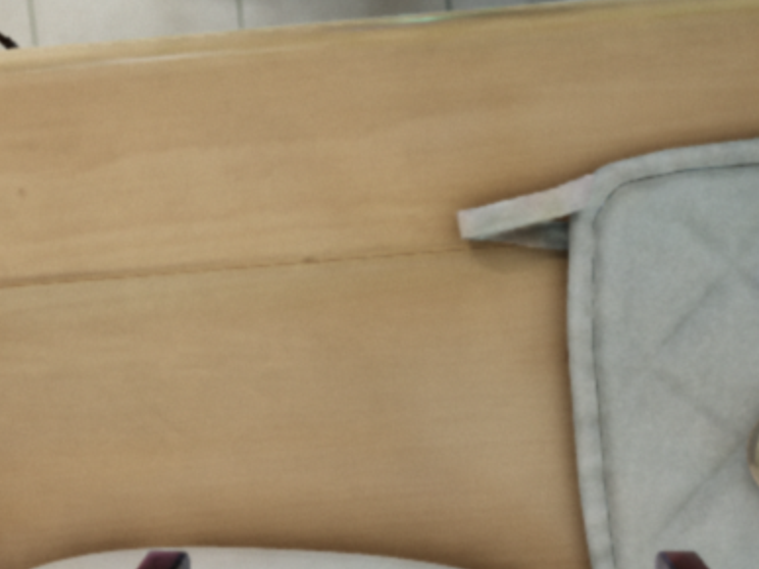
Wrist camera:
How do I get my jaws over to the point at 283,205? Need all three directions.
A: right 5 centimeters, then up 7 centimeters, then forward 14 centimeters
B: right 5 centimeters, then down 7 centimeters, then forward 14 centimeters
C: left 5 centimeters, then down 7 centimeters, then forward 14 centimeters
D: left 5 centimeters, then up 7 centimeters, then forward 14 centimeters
D
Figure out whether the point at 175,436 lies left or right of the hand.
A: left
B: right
A
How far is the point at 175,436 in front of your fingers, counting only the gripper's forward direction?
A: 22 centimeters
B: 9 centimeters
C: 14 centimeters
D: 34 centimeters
C
